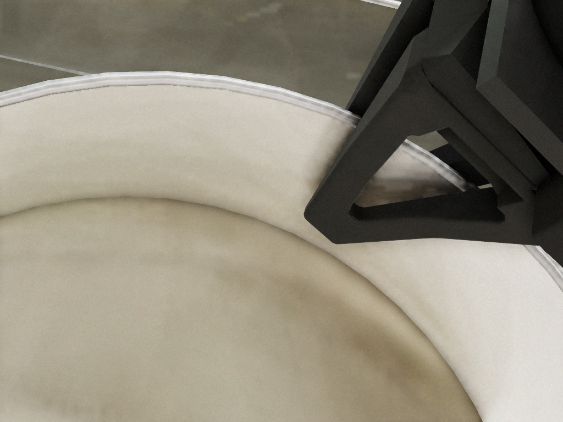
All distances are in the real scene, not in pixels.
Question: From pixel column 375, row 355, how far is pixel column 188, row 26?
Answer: 123mm

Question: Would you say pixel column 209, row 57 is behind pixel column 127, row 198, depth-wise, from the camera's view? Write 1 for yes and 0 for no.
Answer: 1

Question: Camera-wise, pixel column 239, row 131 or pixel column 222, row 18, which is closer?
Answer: pixel column 239, row 131

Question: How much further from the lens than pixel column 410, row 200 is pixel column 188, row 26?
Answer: 57mm

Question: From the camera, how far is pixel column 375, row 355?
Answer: 412mm

